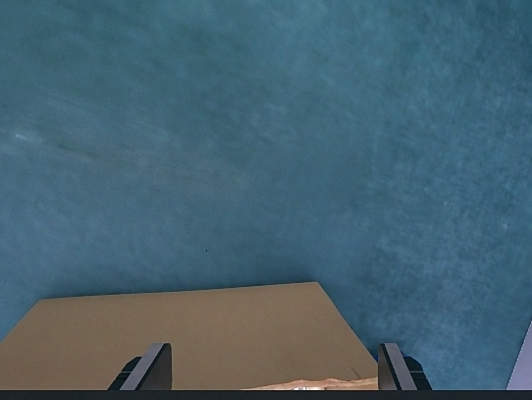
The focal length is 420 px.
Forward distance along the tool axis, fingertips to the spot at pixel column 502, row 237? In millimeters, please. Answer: 258 millimeters
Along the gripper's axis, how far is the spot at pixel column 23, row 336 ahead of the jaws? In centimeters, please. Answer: 8.7 centimeters
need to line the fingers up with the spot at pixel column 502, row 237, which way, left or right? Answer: right
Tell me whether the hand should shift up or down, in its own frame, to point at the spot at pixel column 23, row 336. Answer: down
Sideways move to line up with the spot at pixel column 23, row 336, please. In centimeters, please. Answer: left by 16.6 centimeters
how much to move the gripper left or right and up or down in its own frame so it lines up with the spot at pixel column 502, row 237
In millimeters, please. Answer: right by 218 millimeters, down by 16 millimeters
